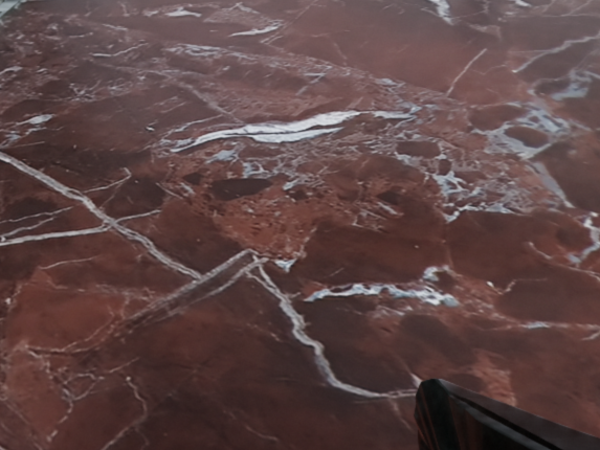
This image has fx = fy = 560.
<question>After a 20 centimeters push forward along its pointing axis, is the end effector still shy of the surface at column 540, row 29? (Y/N)</question>
<answer>Y.</answer>
<question>Which way should you move, and how far in each direction, so you point directly at the surface at column 540, row 29?</question>
<answer>Right 19.3 centimeters; up 8.0 centimeters.</answer>
<question>The surface at column 282, row 212, left of the hand or right of it?</question>
<answer>Right.</answer>
